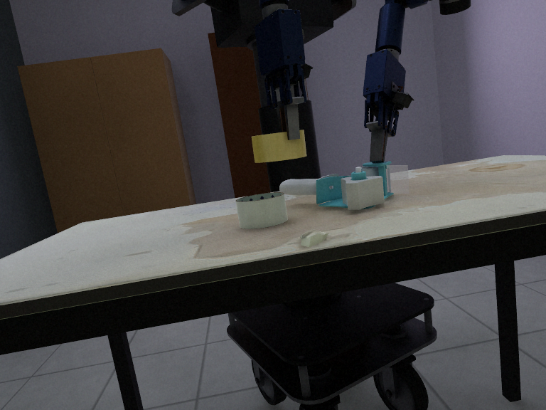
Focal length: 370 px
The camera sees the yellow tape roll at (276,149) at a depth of 62.8 centimeters.
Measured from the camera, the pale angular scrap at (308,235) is 44.8 centimeters away.
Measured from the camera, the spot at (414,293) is 108.7 centimeters away.
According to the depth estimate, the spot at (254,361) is 104.2 centimeters from the camera.
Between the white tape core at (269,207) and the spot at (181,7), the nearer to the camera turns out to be the white tape core at (269,207).
